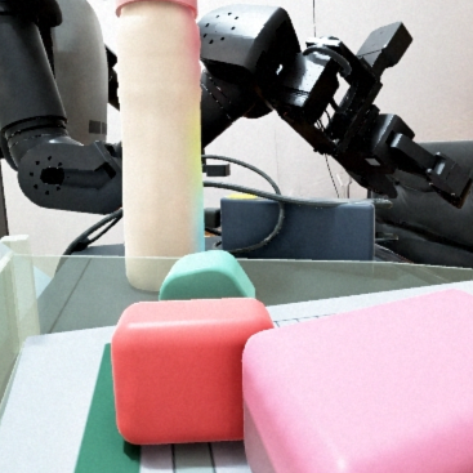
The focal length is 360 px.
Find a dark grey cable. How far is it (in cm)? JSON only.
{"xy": [228, 184], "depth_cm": 31.3}
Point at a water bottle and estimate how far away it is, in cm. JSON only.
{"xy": [173, 116], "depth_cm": 25.0}
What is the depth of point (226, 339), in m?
0.112
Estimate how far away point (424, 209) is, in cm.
85.9
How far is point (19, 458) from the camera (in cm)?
11.5
